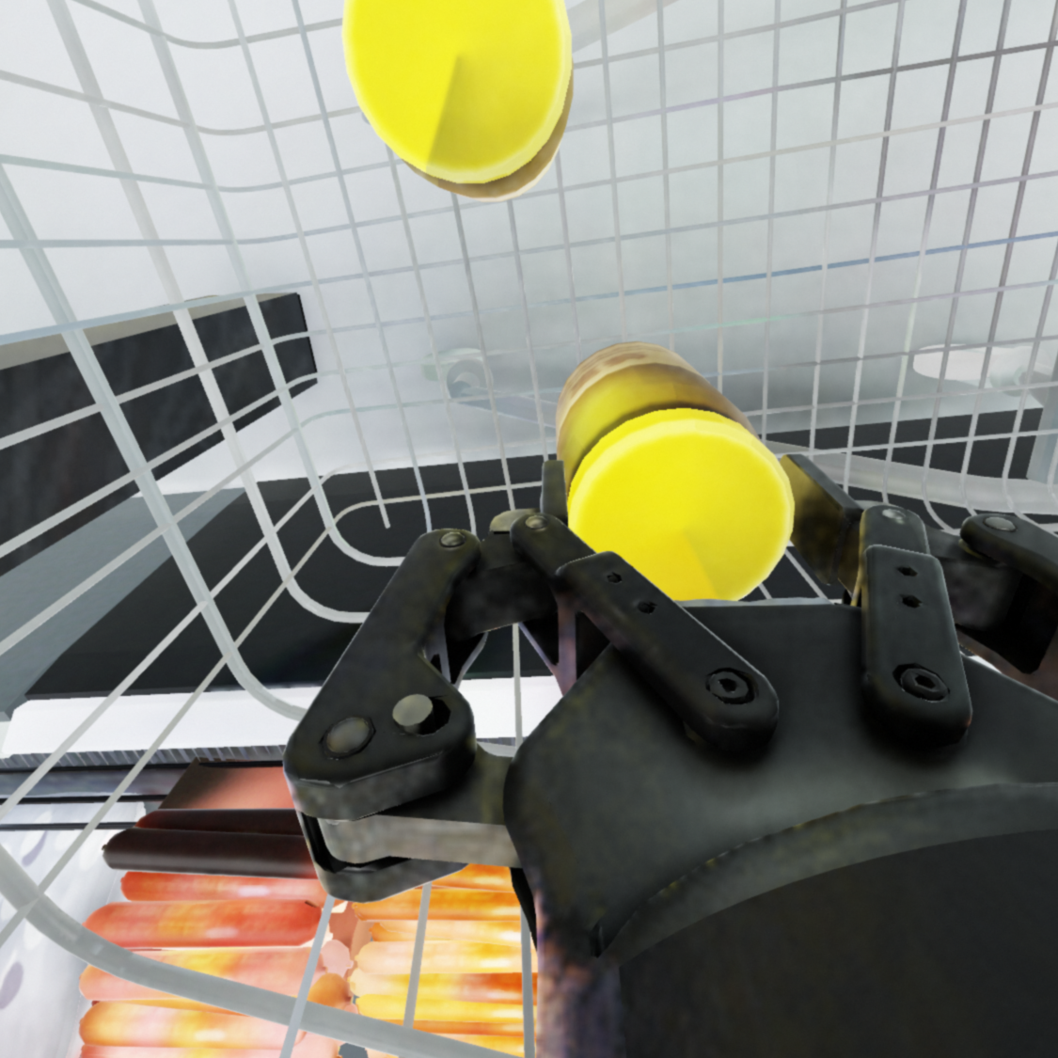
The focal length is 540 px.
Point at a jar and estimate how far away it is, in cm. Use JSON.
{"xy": [490, 51], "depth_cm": 15.0}
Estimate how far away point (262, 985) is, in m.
0.384
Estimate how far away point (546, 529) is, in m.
0.115
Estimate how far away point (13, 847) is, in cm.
48.8
